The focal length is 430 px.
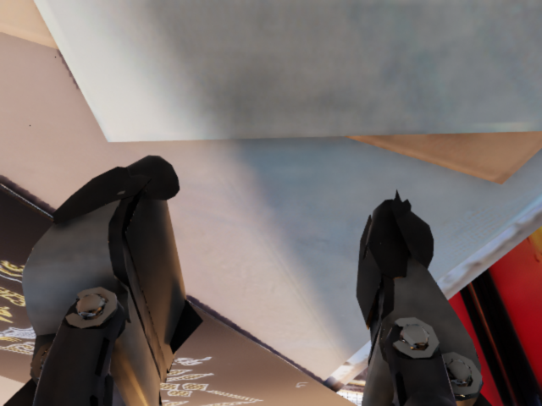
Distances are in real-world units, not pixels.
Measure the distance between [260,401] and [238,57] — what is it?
0.358 metres

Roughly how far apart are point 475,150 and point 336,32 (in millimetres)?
68

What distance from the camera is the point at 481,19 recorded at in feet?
0.373

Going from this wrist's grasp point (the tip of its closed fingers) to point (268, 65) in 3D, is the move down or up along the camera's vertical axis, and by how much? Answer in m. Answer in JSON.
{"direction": "up", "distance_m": 0.045}

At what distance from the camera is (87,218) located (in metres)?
0.087

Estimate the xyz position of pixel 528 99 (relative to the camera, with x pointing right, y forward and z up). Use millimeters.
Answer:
(78, 130, 31)

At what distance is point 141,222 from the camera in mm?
93

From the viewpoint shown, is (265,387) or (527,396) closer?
(265,387)

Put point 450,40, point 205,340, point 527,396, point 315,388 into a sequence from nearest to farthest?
point 450,40 → point 205,340 → point 315,388 → point 527,396

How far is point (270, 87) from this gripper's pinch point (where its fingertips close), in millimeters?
40

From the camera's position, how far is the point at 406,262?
0.104 metres

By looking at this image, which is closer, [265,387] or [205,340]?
[205,340]

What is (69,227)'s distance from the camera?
0.086m

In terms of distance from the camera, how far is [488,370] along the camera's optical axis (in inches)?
27.13

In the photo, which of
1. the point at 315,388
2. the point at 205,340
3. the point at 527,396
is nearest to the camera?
the point at 205,340

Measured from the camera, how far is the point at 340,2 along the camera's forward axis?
0.114 metres

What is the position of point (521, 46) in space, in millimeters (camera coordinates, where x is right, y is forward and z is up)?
(69, 118, 43)

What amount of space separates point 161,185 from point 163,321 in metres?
0.040

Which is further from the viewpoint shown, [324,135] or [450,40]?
[324,135]

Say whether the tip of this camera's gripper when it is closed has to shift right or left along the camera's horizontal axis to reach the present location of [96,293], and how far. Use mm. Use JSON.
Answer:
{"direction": "left", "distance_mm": 33}

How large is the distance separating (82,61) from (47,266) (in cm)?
7.9

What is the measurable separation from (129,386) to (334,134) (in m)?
0.099

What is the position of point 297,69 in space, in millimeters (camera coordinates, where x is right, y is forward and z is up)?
(8, 130, 40)

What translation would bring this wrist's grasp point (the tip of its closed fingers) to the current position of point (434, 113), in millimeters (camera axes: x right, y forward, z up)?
(52, 6, 32)

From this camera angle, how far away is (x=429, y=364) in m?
0.075

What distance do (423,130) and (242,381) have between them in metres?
0.291

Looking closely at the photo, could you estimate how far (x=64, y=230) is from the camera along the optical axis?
8.5 centimetres
